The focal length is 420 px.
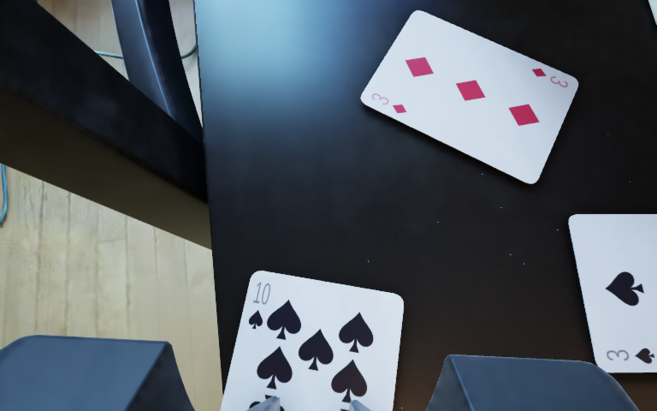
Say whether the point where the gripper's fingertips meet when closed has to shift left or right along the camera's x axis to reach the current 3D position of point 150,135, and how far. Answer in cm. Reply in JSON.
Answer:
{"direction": "left", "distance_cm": 6.8}

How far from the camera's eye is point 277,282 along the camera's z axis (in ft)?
0.556

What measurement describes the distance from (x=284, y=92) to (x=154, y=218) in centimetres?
9.2

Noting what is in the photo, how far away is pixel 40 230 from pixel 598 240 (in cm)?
108.6

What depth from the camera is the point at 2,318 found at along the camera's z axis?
88.0 cm

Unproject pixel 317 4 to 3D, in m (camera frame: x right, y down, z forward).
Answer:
(-0.006, -0.105, 0.218)

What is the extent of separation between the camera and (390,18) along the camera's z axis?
8.47 inches

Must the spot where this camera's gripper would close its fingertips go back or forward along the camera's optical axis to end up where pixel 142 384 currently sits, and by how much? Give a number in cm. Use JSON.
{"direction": "back", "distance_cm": 10.7}

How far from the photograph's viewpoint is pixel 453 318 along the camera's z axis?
16.7cm

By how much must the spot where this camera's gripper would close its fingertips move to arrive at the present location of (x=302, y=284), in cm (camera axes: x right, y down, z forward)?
(-0.6, -4.1, 1.8)

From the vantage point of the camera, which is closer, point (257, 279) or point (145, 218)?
point (257, 279)

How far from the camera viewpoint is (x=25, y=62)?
115mm

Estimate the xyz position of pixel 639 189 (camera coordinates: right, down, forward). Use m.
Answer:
(0.138, -0.007, 0.185)

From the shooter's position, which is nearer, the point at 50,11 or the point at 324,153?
the point at 324,153

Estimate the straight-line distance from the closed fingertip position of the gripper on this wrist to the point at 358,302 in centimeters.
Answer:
4.2

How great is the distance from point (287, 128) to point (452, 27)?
0.099 m

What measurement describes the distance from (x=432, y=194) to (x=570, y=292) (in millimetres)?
68

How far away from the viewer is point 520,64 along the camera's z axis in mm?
203

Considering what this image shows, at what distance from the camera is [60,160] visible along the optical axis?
5.70 inches

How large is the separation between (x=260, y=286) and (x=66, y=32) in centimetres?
11.1

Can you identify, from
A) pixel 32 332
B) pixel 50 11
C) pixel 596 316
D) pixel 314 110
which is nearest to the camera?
pixel 596 316

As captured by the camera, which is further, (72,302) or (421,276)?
(72,302)

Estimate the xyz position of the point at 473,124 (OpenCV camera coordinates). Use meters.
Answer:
(0.067, -0.037, 0.192)

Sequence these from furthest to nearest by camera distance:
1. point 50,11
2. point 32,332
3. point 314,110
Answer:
point 50,11
point 32,332
point 314,110

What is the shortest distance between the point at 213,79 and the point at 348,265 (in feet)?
0.367

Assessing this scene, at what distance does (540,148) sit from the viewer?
0.618 ft

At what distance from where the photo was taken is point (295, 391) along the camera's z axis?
0.157 meters
